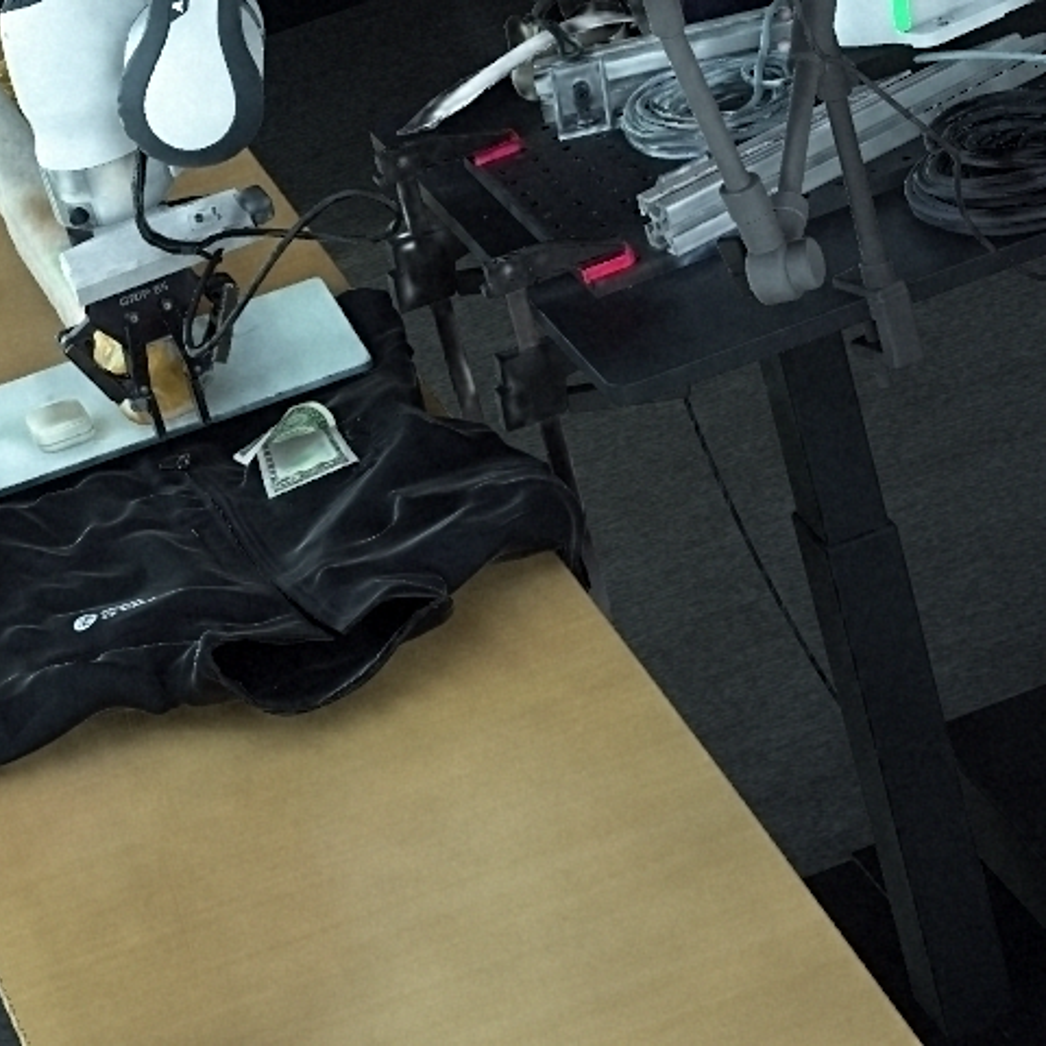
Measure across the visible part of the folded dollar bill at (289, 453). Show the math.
Physical span ~ 6.2 cm
Opposite edges: (261, 470), (335, 427)
Span in pixels = sqrt((335 - 261)**2 + (470 - 427)**2) = 86 px
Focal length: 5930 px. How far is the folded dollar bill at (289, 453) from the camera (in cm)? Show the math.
Depth = focal length * physical span / span in pixels = 5930 * 6.2 / 86 = 427.5 cm
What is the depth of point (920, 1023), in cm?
452.8
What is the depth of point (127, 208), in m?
4.157
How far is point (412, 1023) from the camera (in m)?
3.535
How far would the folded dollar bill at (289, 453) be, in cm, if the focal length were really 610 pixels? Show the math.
Depth = focal length * physical span / span in pixels = 610 * 6.2 / 86 = 44.0 cm
